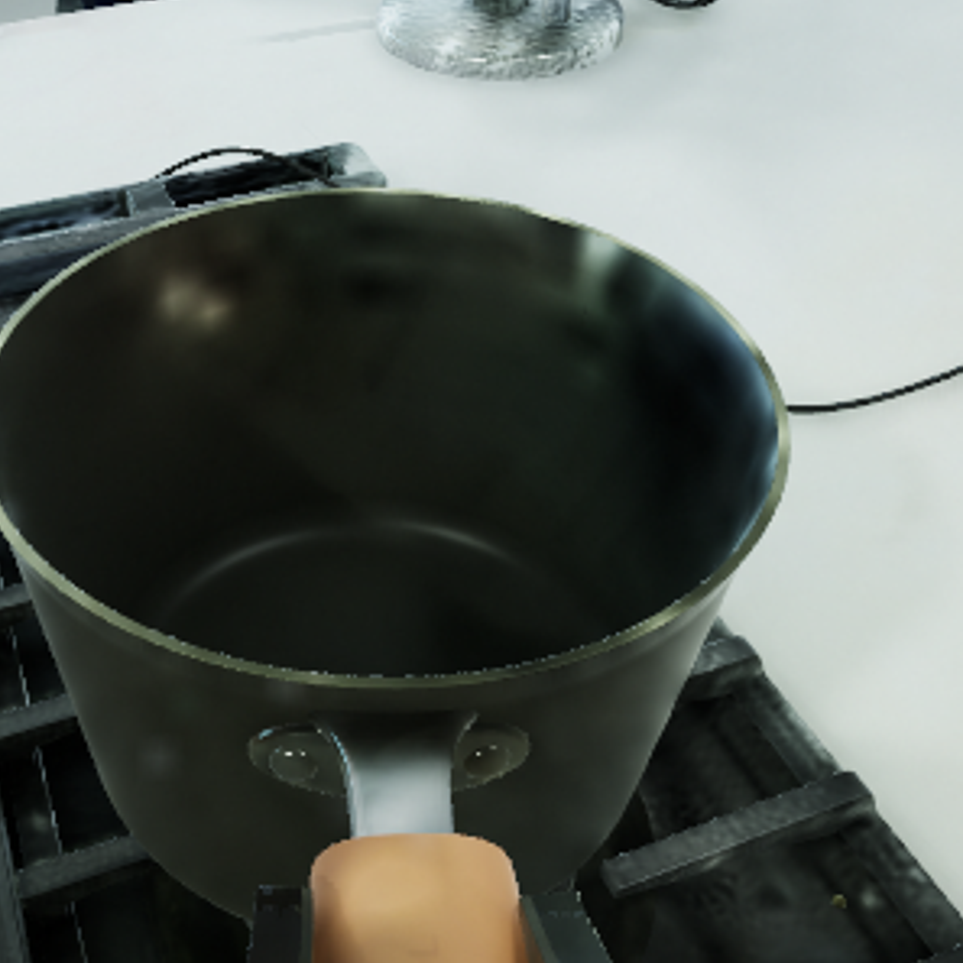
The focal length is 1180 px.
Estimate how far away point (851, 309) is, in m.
0.601
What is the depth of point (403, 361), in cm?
34.3
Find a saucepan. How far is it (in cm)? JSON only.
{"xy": [293, 455], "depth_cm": 35.9}
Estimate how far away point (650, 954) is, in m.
0.382
